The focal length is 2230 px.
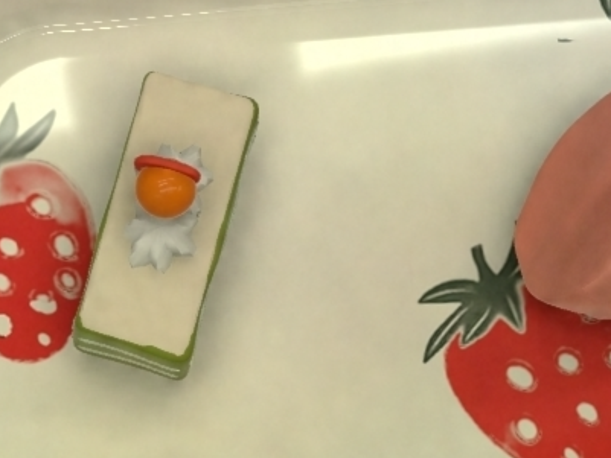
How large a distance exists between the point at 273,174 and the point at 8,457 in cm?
9.5

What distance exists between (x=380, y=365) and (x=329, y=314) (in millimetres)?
18

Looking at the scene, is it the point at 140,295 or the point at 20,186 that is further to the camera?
the point at 20,186

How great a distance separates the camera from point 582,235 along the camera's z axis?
517mm

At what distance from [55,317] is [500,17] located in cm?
13.6

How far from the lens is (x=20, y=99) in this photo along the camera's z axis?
55.2 cm

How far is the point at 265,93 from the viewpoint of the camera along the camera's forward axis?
1.827 ft

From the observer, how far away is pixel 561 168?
1.771 ft

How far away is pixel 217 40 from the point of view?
0.559 metres

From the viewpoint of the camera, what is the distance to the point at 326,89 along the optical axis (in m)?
0.558

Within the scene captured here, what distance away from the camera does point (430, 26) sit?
56.4 centimetres

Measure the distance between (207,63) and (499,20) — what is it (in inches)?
2.94

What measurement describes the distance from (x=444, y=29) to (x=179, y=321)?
0.368ft

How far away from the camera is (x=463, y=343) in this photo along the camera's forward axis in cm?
54.5

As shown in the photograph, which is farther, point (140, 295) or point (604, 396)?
point (604, 396)

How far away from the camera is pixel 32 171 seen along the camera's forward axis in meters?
0.548

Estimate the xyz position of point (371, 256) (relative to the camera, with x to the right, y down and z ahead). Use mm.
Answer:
(16, 7, 549)

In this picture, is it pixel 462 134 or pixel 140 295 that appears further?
pixel 462 134

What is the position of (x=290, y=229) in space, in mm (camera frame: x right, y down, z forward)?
(-4, 0, 549)

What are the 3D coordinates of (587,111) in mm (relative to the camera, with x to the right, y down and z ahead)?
(68, -28, 542)

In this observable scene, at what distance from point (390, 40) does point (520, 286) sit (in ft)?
0.232
